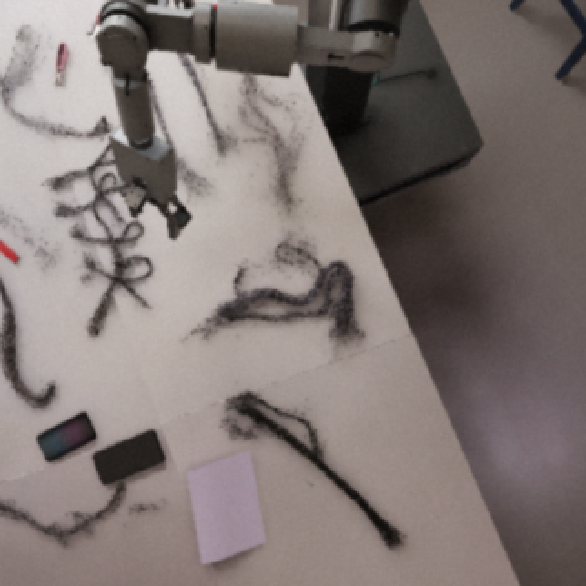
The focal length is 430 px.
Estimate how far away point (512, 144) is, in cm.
163.9
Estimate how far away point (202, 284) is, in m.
0.986
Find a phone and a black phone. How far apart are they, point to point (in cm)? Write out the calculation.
Phone: pixel (51, 441), depth ≈ 101.0 cm
Black phone: pixel (151, 454), depth ≈ 97.5 cm
Gap in the image plane ≈ 24.6 cm
Depth gap = 101.0 - 97.5 = 3.5 cm
Total distance = √(gap in the image plane² + depth gap²) = √(24.6² + 3.5²) = 24.8 cm
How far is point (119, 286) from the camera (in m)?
1.006
